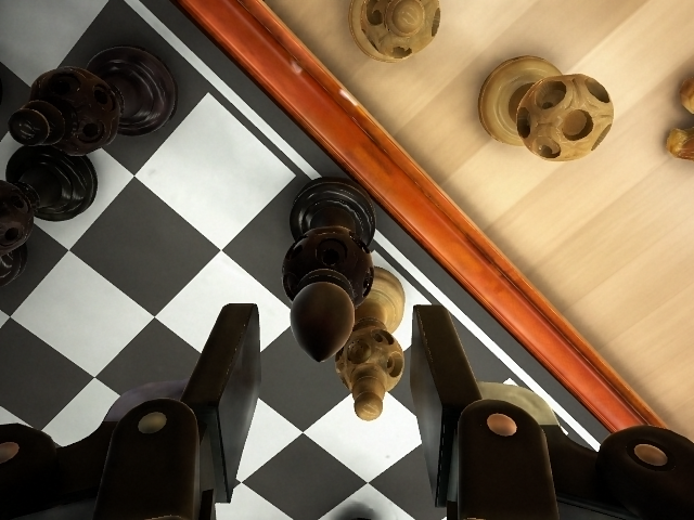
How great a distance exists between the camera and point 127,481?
2.78 inches

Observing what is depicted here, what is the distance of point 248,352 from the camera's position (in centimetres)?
11.0

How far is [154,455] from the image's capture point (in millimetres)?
75

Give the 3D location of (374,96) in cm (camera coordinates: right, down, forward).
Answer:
(1.0, -5.9, 20.6)

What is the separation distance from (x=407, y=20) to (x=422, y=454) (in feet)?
0.59

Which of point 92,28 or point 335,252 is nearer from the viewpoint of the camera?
point 335,252

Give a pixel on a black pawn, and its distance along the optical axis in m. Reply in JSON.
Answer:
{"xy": [115, 100], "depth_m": 0.147}

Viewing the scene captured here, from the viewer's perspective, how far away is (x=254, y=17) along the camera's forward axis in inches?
7.17

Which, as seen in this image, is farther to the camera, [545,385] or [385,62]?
[545,385]

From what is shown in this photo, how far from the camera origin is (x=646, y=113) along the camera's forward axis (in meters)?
0.21

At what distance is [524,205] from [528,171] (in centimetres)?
1.3

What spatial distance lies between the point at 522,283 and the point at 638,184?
5.8 centimetres

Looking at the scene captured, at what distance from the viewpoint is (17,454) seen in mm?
75

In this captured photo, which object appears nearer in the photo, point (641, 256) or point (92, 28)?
point (92, 28)

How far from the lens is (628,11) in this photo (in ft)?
0.64

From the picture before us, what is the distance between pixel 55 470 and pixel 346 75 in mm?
162

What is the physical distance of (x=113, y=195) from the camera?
0.20m

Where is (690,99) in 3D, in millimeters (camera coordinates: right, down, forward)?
(119, -56, 197)
